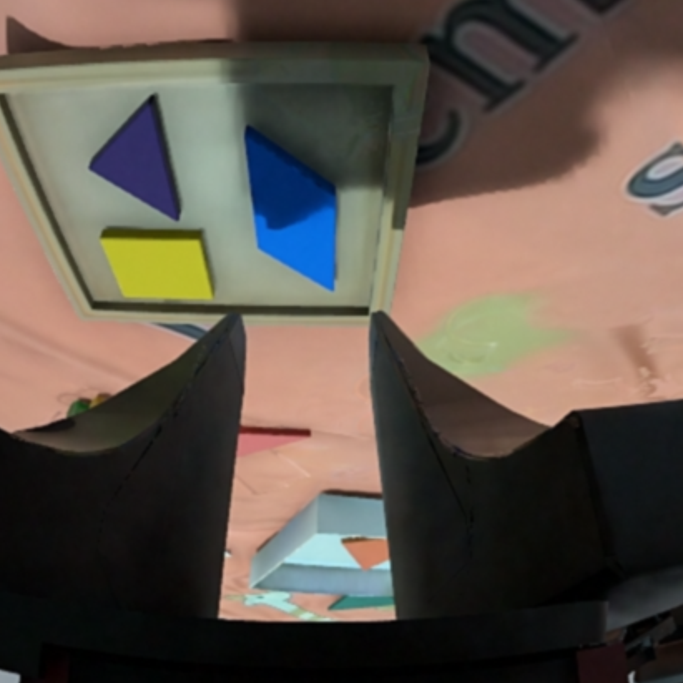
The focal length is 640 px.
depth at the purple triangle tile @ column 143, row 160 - 6 inches
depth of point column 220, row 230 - 7 inches
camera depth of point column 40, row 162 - 6 inches
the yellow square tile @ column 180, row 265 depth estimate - 7 inches
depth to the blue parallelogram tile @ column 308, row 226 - 7 inches
